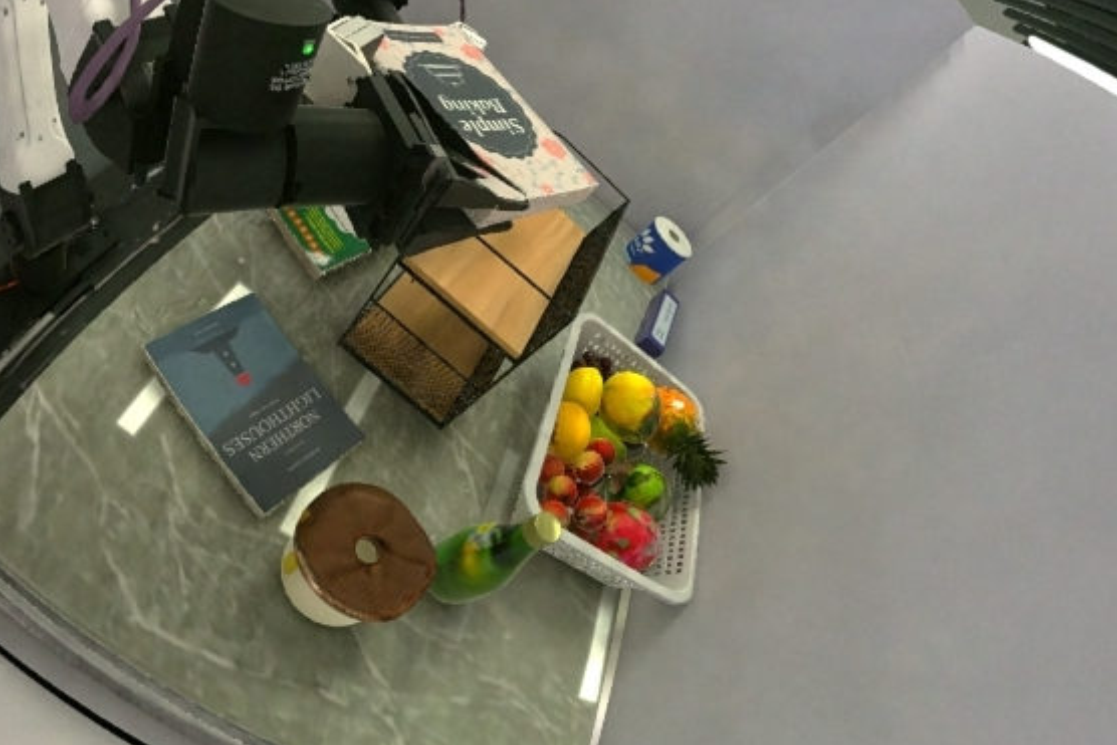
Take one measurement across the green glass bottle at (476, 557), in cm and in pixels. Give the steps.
True size ≈ 6.8 cm
Endpoints: (462, 528), (494, 592)
Size in pixels = √((494 - 462)² + (592 - 528)²) = 72 px
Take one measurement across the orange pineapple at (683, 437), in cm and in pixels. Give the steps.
True size ≈ 7.1 cm
Endpoints: (664, 455), (703, 421)
Size in pixels = √((703 - 664)² + (455 - 421)²) = 52 px
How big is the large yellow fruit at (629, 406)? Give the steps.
True size ≈ 8.9 cm
Endpoints: (629, 371), (629, 441)
Size in pixels = 441 - 371 = 70 px
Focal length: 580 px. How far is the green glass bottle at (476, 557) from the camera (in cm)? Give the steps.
Distance from the camera = focal length · true size / size in pixels = 580 · 6.8 / 72 = 54.8 cm
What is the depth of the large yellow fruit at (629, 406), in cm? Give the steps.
Distance from the camera = focal length · true size / size in pixels = 580 · 8.9 / 70 = 73.7 cm
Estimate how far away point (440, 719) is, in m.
0.493
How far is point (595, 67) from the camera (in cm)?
103.8
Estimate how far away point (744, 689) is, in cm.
47.5
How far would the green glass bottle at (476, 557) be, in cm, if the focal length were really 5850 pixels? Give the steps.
Distance from the camera = focal length · true size / size in pixels = 5850 · 6.8 / 72 = 552.5 cm
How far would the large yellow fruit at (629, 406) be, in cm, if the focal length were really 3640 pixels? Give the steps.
Distance from the camera = focal length · true size / size in pixels = 3640 · 8.9 / 70 = 462.8 cm
